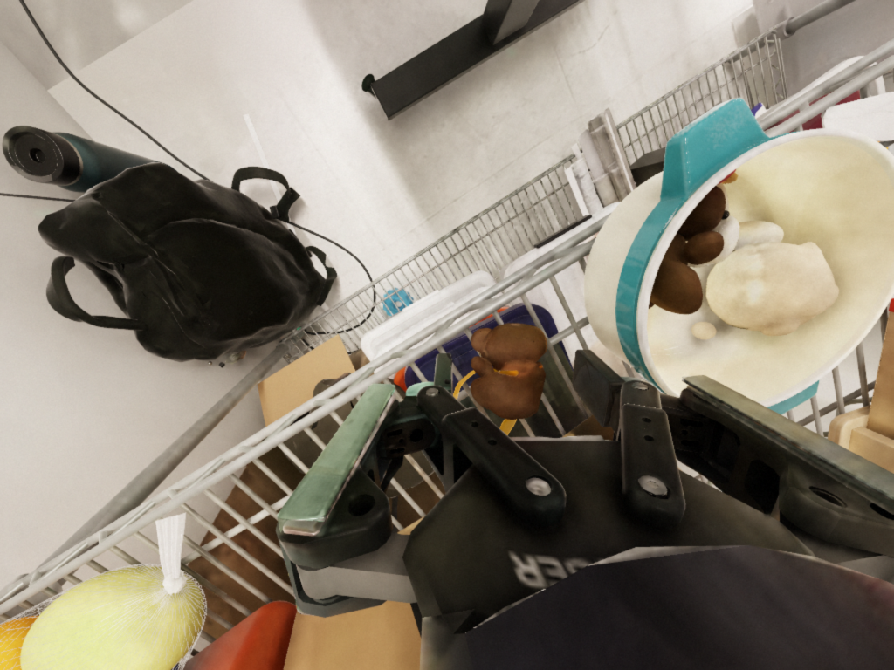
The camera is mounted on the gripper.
how far the pale beige toy at x=759, y=277 from gripper fingers
(in mm) -> about 139 millimetres
Compute the lateral displacement of the surface at x=795, y=256 from the center of the fingertips. (in mm) -> right by 140 millimetres
How far should the end effector advance along its axis to be level with the surface at x=795, y=256 (mm)? -> about 6 millimetres
How far vertically does the surface at x=720, y=368 sit from the gripper's forward line, in the gripper's own frame (mm)? -> down by 10 millimetres
